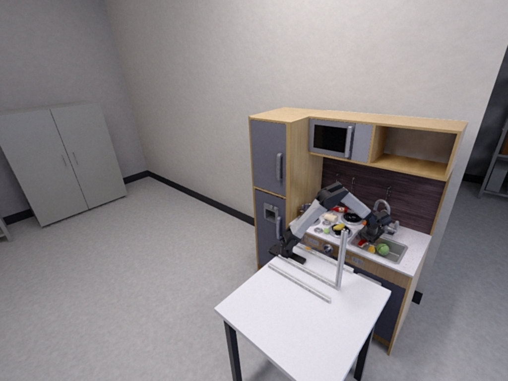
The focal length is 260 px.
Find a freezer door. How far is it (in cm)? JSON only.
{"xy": [267, 137], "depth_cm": 145.7}
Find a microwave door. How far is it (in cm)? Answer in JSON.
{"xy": [327, 138], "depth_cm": 140.3}
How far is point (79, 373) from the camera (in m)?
1.438
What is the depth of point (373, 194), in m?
1.554
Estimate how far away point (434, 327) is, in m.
1.574
